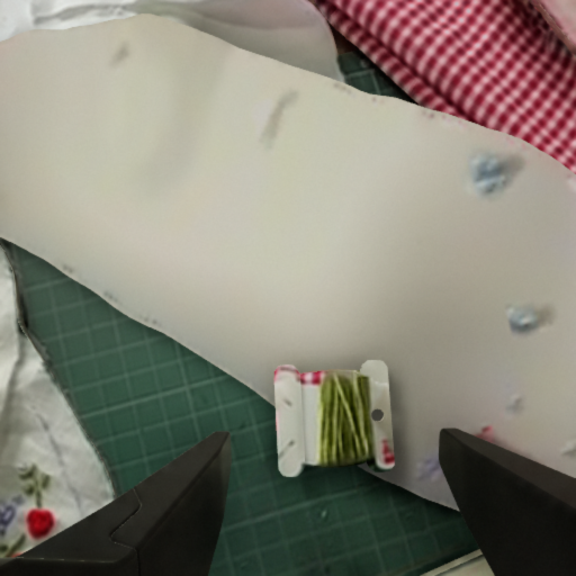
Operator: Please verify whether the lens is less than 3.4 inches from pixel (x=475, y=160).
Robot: Nope.
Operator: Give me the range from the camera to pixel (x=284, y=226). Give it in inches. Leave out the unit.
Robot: 5.3
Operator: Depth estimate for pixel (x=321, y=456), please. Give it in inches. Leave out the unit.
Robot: 4.8
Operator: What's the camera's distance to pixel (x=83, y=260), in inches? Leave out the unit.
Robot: 5.3
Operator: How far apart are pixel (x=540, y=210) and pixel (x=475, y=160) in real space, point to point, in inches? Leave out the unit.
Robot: 1.2
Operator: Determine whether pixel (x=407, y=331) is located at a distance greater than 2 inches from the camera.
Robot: Yep.
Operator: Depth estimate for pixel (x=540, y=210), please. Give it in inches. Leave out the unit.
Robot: 5.3
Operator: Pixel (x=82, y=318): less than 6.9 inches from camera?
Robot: Yep.
